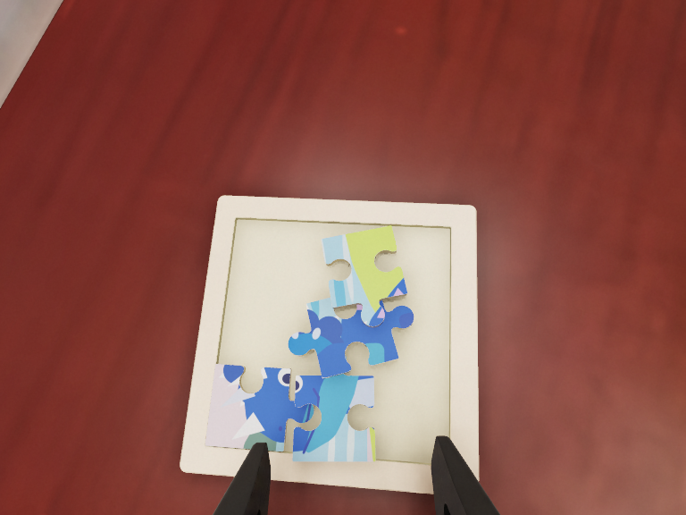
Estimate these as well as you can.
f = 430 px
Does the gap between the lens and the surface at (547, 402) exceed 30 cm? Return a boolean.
false
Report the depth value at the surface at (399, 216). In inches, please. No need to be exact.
7 in, roughly.
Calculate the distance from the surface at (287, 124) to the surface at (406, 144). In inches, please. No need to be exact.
My estimate is 2 in.
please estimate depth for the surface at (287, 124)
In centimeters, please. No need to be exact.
20 cm or so.
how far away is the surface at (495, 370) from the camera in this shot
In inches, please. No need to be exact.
Somewhere near 7 in.
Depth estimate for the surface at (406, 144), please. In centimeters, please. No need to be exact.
The depth is 19 cm.
